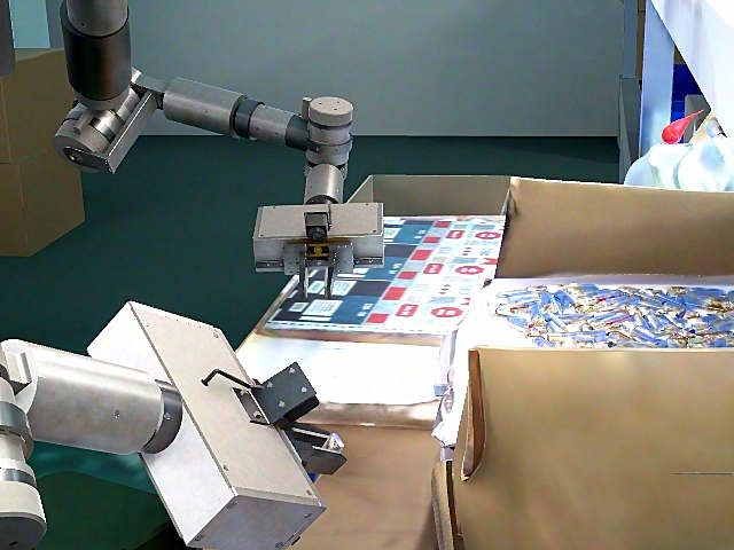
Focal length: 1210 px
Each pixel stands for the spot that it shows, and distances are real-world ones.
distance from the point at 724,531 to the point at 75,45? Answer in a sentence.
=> I'd say 0.96 m.
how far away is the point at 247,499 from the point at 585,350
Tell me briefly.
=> About 0.28 m.
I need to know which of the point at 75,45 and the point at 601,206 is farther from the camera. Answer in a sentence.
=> The point at 75,45 is farther.
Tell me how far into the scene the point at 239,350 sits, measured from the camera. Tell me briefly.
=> Looks like 1.46 m.
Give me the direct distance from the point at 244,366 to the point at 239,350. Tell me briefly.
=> Looks like 0.06 m.
